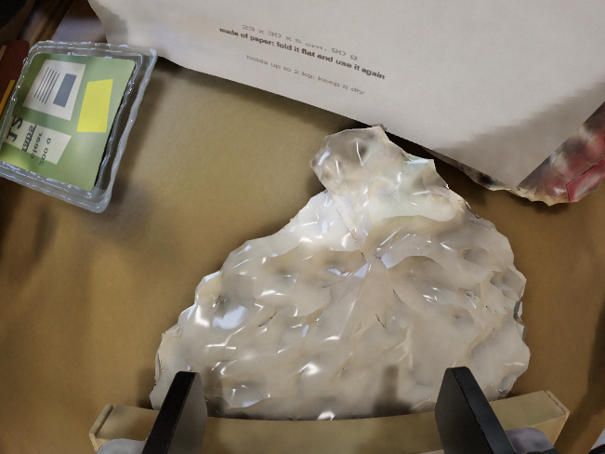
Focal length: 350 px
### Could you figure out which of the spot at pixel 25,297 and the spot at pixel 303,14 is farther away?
The spot at pixel 25,297.

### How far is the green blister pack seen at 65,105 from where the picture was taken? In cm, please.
15.0 cm.

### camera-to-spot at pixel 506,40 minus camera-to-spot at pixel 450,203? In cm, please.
-5.4 cm.

